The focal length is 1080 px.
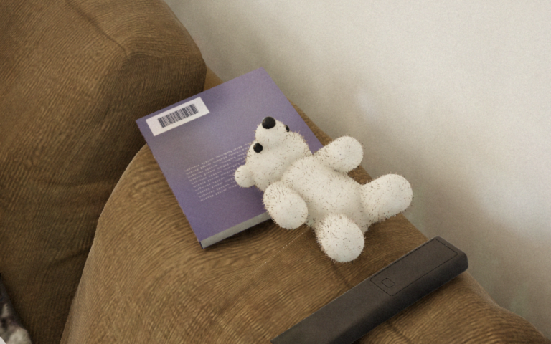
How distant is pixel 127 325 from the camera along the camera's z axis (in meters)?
1.08

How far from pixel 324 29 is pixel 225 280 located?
40.4cm

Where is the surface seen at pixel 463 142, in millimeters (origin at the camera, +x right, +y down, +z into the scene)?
(194, -31, 1108)

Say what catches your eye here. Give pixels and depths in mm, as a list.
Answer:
- white teddy bear [326, 208]: 973 mm
- remote [412, 266]: 926 mm

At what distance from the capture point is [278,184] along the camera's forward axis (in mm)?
1002

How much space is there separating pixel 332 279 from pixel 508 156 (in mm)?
228

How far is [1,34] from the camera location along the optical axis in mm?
1414

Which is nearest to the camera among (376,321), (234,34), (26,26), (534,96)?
(376,321)

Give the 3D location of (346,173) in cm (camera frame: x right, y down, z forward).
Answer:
(6.7, 0.1, 101.1)

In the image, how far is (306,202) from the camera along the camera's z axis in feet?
3.24

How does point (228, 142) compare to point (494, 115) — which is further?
point (228, 142)

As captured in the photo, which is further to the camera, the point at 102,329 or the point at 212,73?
the point at 212,73

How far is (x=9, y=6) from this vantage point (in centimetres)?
143.3

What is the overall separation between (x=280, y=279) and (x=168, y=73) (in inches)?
14.44

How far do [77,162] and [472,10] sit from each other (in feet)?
1.67

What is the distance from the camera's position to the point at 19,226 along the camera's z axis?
4.226 ft

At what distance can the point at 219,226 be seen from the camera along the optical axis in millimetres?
1034

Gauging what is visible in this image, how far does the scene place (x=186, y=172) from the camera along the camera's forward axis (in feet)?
3.63
